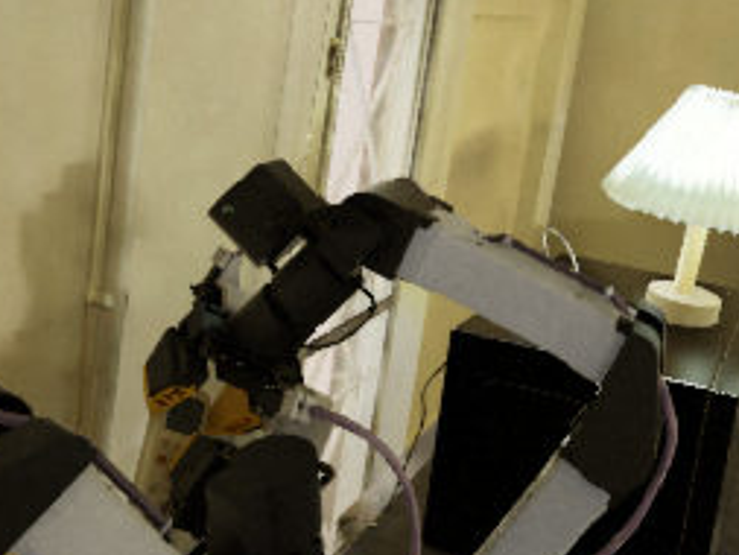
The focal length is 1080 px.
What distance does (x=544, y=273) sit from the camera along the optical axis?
0.828 metres

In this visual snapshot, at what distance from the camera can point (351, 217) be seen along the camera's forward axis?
82.8 cm

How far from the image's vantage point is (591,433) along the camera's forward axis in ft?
2.646

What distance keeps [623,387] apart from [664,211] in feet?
1.267

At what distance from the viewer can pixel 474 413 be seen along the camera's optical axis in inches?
43.95

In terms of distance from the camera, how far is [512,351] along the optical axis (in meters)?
1.085

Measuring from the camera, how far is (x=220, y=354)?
0.894m

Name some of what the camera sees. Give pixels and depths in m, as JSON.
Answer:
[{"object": "lamp", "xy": [717, 173], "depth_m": 1.111}]

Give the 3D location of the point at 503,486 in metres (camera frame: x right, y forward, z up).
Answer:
(0.140, 1.119, -0.213)

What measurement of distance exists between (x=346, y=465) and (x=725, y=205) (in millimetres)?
874

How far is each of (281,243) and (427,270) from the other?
123mm

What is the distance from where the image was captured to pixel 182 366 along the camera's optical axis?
0.906 meters

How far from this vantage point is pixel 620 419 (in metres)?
0.796

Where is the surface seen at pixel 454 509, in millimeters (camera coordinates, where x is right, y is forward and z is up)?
(91, 1148, -240)

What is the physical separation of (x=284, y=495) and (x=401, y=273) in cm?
19.6
